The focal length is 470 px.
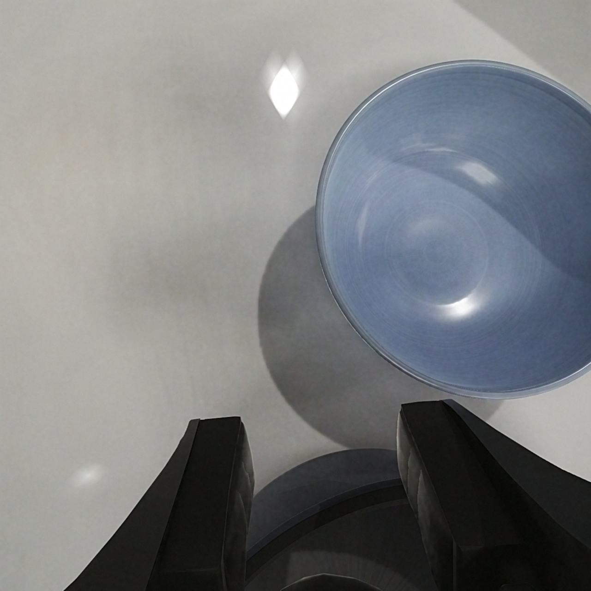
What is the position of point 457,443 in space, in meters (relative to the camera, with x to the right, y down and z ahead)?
(0.033, 0.030, 0.095)

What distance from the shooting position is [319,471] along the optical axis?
182 mm

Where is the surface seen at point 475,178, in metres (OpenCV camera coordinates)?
(0.089, -0.058, 0.229)

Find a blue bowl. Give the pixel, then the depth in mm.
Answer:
(503, 313), 221 mm

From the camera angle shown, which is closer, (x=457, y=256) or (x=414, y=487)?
(x=414, y=487)

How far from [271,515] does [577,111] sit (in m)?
0.196

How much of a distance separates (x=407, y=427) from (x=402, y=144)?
15.6 centimetres

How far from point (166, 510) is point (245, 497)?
0.017 metres

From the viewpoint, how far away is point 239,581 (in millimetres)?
81

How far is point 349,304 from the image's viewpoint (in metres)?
0.204

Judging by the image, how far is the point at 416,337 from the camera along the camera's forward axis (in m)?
0.215

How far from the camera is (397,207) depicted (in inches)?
8.98

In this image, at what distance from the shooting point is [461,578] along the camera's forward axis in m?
0.075

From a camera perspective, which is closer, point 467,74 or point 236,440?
point 236,440

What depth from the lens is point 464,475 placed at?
0.285ft

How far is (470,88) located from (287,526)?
18.3 centimetres

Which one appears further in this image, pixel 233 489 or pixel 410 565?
pixel 410 565

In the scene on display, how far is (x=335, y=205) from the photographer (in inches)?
8.17
